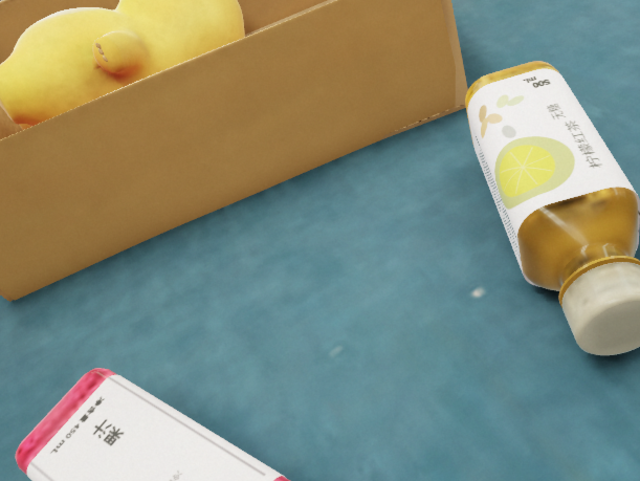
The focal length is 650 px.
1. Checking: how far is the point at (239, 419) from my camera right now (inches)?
13.6 inches
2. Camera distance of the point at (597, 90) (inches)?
16.6 inches
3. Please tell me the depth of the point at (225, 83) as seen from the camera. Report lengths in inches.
16.1 inches
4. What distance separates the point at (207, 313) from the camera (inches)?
16.0 inches
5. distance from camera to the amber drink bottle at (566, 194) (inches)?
11.4 inches
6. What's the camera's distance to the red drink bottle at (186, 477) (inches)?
10.4 inches
